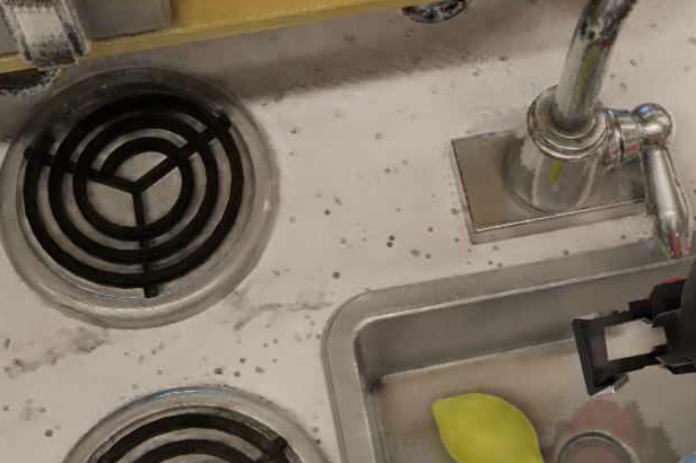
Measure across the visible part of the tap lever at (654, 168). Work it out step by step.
True span ≈ 7.6 cm
Edge pixels: (640, 103), (675, 259)
Apparent span = sqrt((675 - 640)^2 + (259 - 103)^2) = 160 px
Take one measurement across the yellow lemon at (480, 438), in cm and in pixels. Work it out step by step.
True span ≈ 4.3 cm
Edge pixels: (446, 448), (530, 424)
Apparent span = sqrt((530 - 446)^2 + (448 - 424)^2) = 87 px
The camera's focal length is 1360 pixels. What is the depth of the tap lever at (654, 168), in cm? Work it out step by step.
Distance = focal length * true span / apparent span = 1360 * 7.6 / 160 = 64.6 cm
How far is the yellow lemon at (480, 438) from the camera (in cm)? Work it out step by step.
Distance = focal length * true span / apparent span = 1360 * 4.3 / 87 = 67.2 cm
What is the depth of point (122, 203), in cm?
65.5
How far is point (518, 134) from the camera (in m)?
0.634
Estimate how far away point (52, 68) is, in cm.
37.2
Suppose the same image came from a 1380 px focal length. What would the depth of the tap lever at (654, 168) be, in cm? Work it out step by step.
Distance = focal length * true span / apparent span = 1380 * 7.6 / 160 = 65.5 cm
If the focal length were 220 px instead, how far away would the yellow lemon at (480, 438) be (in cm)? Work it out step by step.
Distance = focal length * true span / apparent span = 220 * 4.3 / 87 = 10.9 cm
